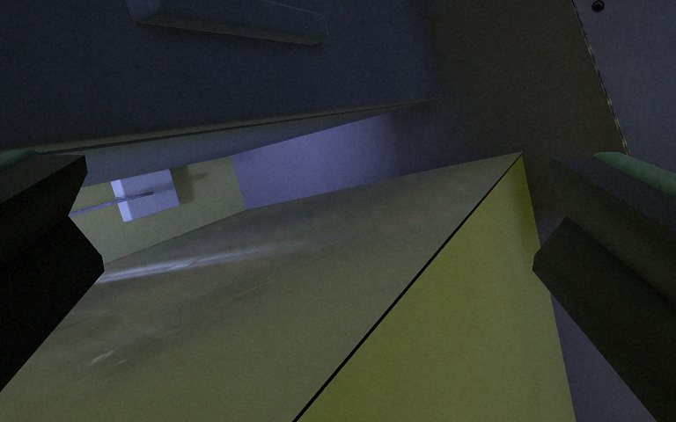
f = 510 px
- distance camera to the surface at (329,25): 48 centimeters.
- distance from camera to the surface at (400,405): 27 centimeters.
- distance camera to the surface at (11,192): 7 centimeters.
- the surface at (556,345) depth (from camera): 85 centimeters.
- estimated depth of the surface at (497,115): 85 centimeters.
